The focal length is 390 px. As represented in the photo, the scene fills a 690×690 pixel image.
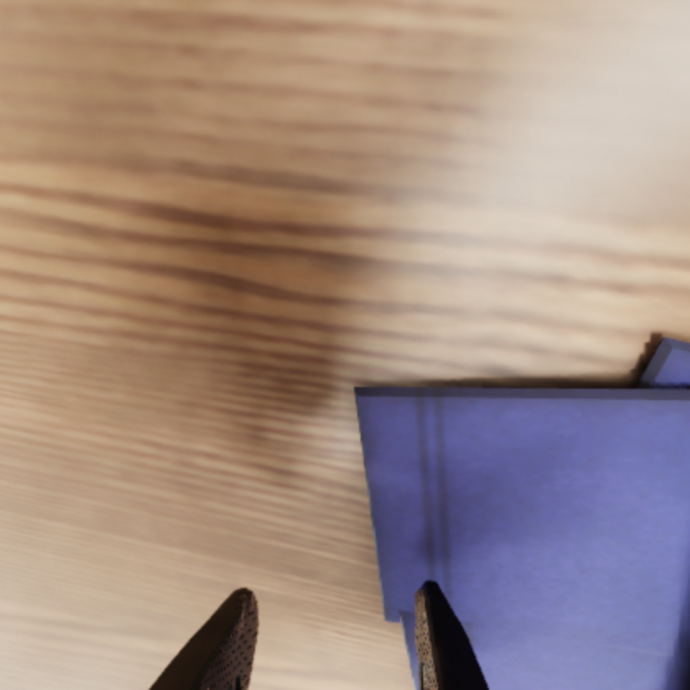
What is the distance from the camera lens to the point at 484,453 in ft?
0.274

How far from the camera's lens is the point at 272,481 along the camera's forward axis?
11.2cm

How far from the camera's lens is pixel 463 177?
6.8 cm

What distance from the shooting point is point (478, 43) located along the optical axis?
5.9 centimetres

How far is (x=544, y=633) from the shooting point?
10.0 centimetres

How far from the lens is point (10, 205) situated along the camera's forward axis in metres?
0.092

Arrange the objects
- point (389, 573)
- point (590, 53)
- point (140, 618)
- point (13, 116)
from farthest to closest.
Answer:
1. point (140, 618)
2. point (389, 573)
3. point (13, 116)
4. point (590, 53)

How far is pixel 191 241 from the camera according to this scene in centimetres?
8.6

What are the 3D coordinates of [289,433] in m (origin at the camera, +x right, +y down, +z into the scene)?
(-0.013, 0.022, 0.103)

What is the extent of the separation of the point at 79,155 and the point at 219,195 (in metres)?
0.030

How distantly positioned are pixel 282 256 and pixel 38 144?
0.054 m

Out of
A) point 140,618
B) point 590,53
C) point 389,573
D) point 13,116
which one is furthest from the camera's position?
point 140,618

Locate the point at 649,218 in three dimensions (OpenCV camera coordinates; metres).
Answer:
(0.056, -0.023, 0.063)

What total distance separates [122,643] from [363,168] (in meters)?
0.193

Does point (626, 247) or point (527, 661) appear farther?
point (527, 661)

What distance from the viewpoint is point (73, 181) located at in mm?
86

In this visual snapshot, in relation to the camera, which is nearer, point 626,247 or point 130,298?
point 626,247

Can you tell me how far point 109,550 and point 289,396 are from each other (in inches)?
3.67

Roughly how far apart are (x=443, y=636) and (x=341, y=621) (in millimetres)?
71

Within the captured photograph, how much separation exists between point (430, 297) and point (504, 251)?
17mm

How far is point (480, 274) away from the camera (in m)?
0.075

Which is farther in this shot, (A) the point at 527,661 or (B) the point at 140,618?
(B) the point at 140,618

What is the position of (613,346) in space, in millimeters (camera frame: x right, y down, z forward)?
(56, 0, 74)
